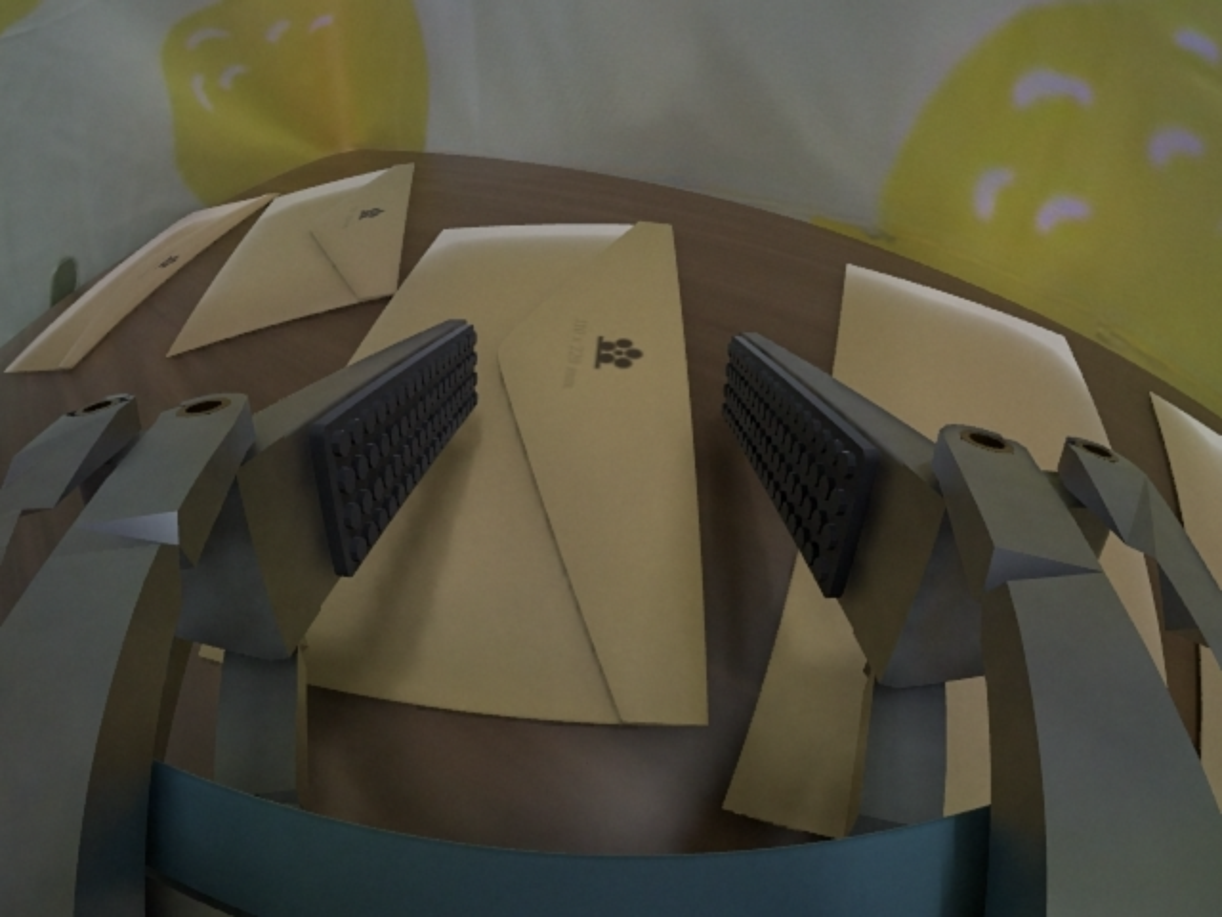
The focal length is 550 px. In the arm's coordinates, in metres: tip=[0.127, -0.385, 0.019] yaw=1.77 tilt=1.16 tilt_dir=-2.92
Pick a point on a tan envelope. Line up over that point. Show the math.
Tan envelope: pixel (180, 247)
Spot straight below the gripper: (602, 416)
Error right in the image ≈ -0.284 m
Error up in the image ≈ 0.174 m
Image right, in the arm's axes = (cos(yaw), sin(yaw)) = (cos(1.77), sin(1.77)) = (-0.198, 0.980)
Image up, in the arm's axes = (-sin(yaw), cos(yaw)) = (-0.980, -0.198)
Move = error right × image right + error up × image up = -0.284 × (-0.198, 0.980) + 0.174 × (-0.980, -0.198) = (-0.114, -0.313) m
Goal = tip + move = (0.127, -0.385) + (-0.114, -0.313) = (0.013, -0.698) m
Distance to move = √((-0.114)² + (-0.313)²) = 0.333 m
Lined up before the move (within 0.02 m)? 0.333 ≥ 0.02, so no
